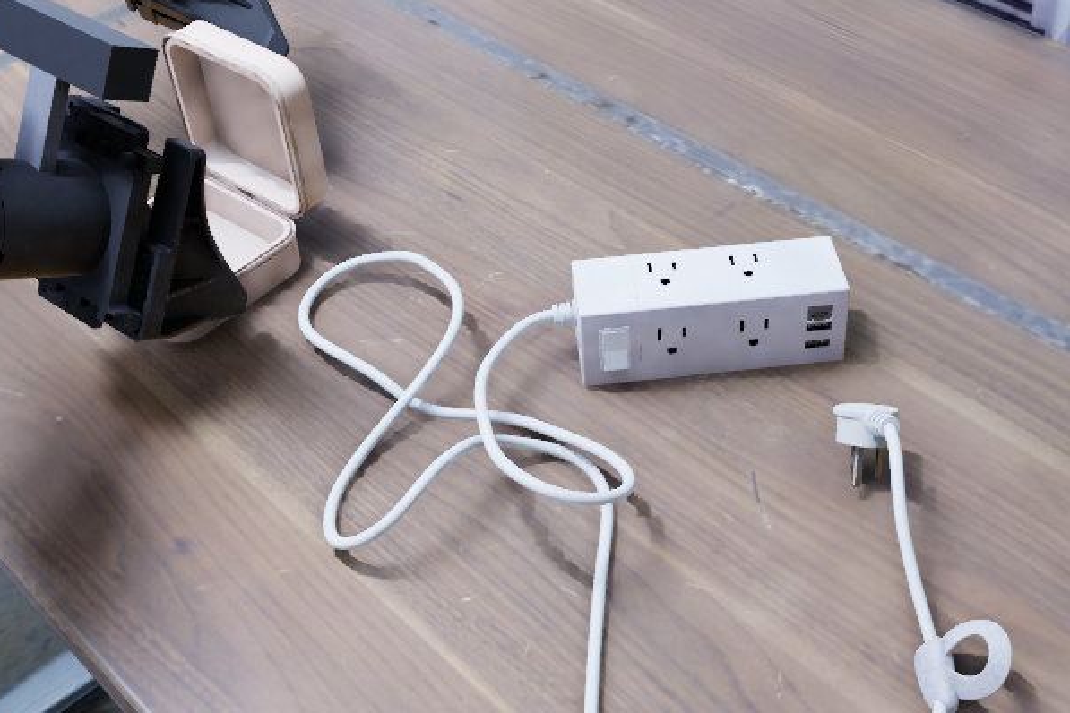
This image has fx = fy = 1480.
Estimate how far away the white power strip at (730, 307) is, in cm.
77.7
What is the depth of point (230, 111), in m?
0.871
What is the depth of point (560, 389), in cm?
78.2
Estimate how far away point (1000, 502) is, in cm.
71.5
